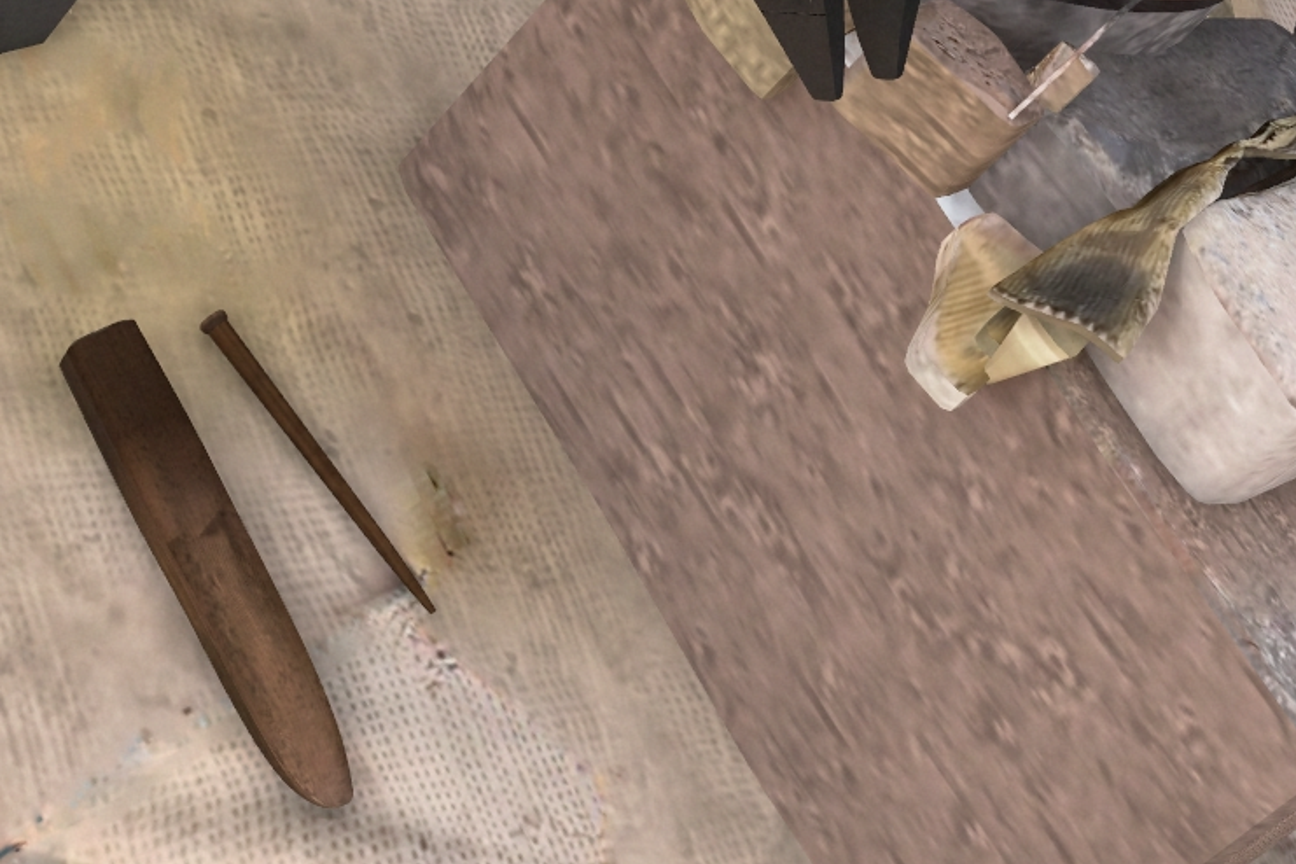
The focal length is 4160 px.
Query: Give the true size of the flat brown wooden stick at column 222, row 557 along its longest axis. [meters] No need to be exact. Tell me briefly.
Result: Estimated 0.2 m.
Query: 0.092 m wide hole, the flat brown wooden stick at column 222, row 557 pass or not
Result: yes
Query: If you measured straight from the flat brown wooden stick at column 222, row 557 to the twisted cloth strip at column 1106, row 306 with a ruler, what would you get in meters? No need to be exact. Tell me briefly.
Result: Close to 0.4 m.
